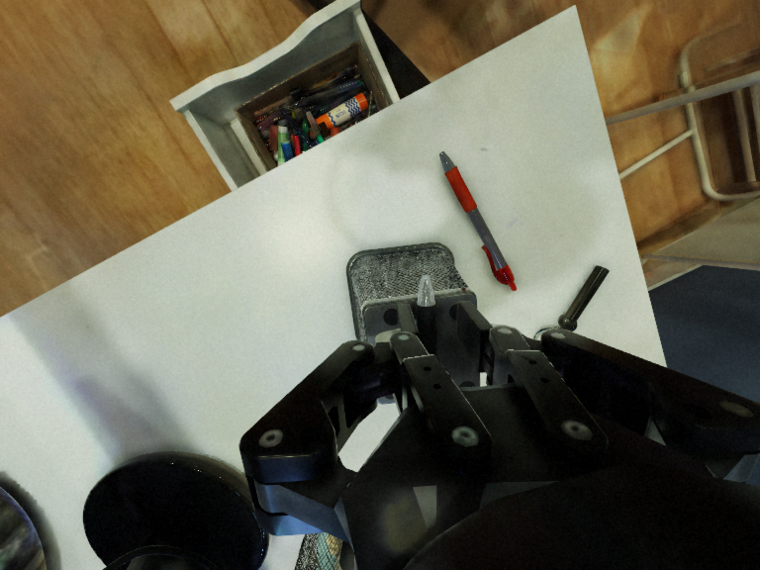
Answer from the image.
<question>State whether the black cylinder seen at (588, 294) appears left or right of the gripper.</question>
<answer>Easy: right.</answer>
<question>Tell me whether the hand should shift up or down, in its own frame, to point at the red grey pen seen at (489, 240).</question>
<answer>You'd move up.</answer>
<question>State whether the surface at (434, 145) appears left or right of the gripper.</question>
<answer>Easy: right.</answer>
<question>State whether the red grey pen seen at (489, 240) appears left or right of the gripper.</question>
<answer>Easy: right.</answer>
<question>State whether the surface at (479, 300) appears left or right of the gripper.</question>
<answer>Easy: right.</answer>
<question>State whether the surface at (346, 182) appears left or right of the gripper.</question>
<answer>Easy: left.</answer>
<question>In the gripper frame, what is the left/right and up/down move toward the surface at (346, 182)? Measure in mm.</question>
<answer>To center the surface at (346, 182) on the tool axis, the gripper moves 55 millimeters left and 77 millimeters up.</answer>
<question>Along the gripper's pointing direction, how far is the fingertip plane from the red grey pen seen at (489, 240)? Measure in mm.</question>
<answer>Roughly 108 millimeters ahead of the tips.</answer>
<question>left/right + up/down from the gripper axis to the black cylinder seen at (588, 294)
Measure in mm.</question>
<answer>It's 171 millimeters right and 24 millimeters down in the gripper's frame.</answer>
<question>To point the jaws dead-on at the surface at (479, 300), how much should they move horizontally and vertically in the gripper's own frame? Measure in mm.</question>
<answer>In gripper coordinates, pointing the fingers straight at the surface at (479, 300) calls for a shift of 70 millimeters right and 32 millimeters down.</answer>
